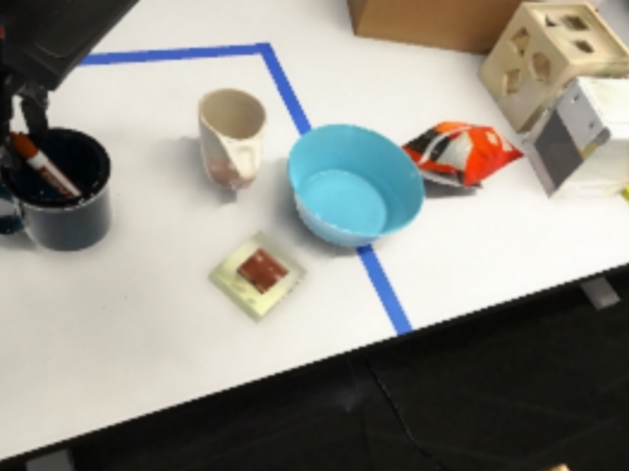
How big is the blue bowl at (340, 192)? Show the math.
Actual size ≈ 16.2 cm
Opposite edges: (328, 124), (380, 238)
Apparent size = √((380 - 328)² + (238 - 124)²) = 125 px
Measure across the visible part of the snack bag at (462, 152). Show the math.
Actual size ≈ 10.5 cm
Opposite edges: (440, 122), (483, 180)
Apparent size = √((483 - 440)² + (180 - 122)²) = 72 px
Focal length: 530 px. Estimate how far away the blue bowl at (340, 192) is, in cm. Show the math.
Depth = focal length × actual size / apparent size = 530 × 16.2 / 125 = 68.7 cm
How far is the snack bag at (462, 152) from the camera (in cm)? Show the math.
Depth = focal length × actual size / apparent size = 530 × 10.5 / 72 = 77.3 cm
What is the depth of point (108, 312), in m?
0.560
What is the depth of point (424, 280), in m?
0.675
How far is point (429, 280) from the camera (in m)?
0.677
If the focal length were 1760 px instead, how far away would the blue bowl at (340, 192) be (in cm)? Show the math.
Depth = focal length × actual size / apparent size = 1760 × 16.2 / 125 = 228.1 cm
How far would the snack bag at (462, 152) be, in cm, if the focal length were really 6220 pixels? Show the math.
Depth = focal length × actual size / apparent size = 6220 × 10.5 / 72 = 907.1 cm
